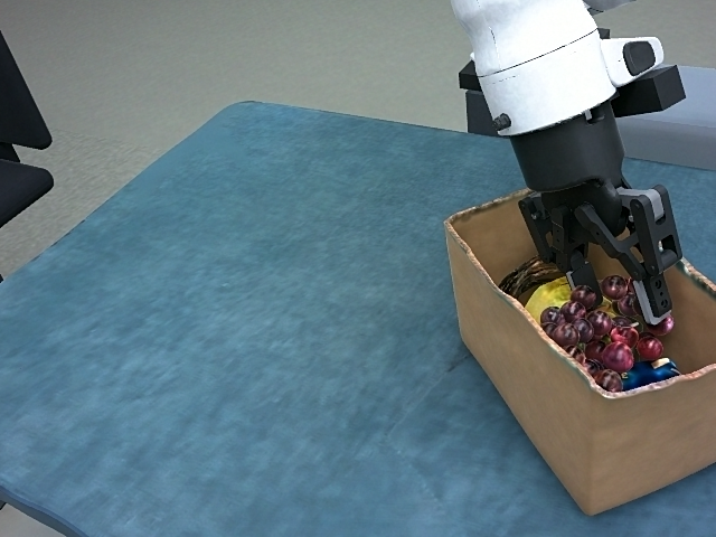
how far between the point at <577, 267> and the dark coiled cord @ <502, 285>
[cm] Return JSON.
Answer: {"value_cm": 6.8}
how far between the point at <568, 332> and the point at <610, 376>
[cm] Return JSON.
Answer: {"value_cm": 4.1}
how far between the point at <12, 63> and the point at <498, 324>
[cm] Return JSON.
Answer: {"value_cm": 142.4}
